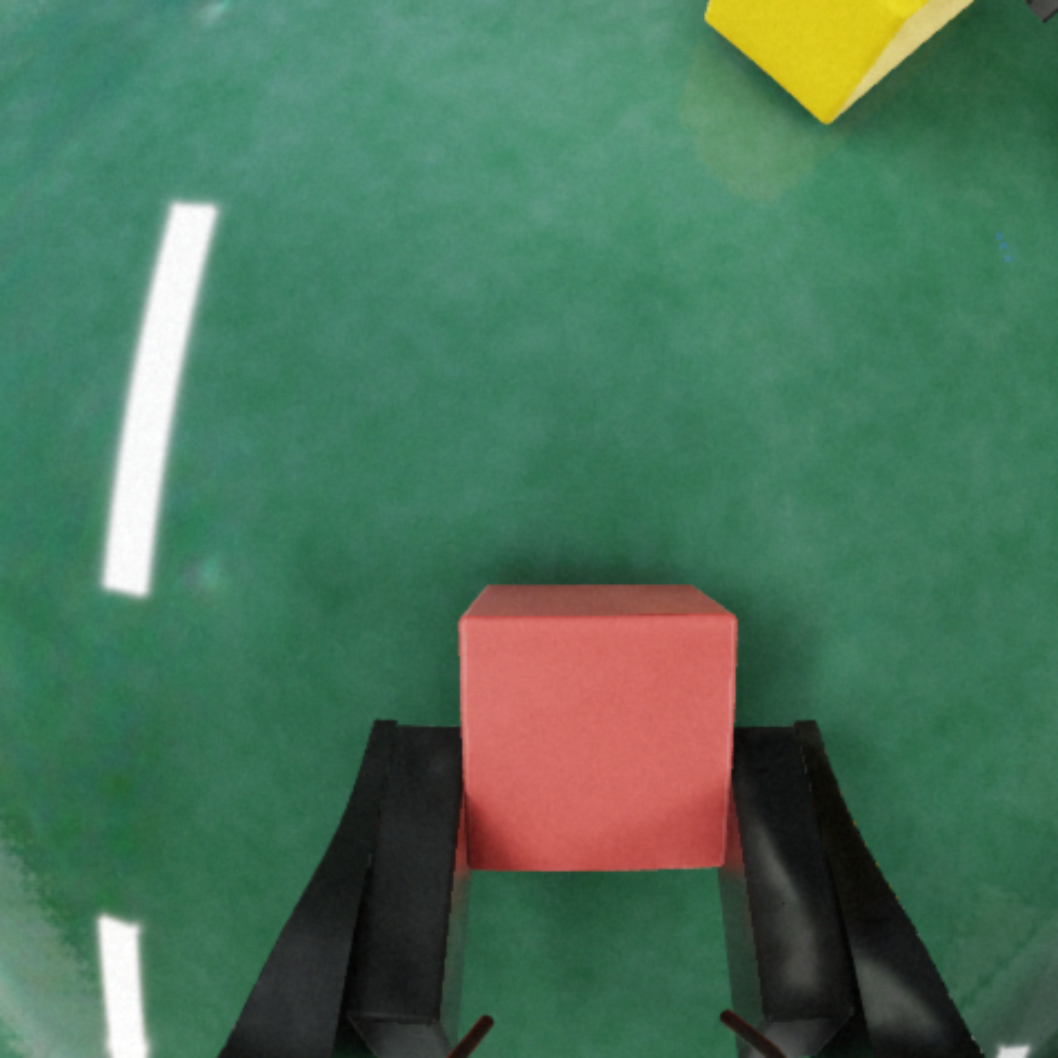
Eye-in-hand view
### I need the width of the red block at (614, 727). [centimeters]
Approximately 3.5 centimeters.

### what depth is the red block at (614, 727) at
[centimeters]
10.0 centimeters.

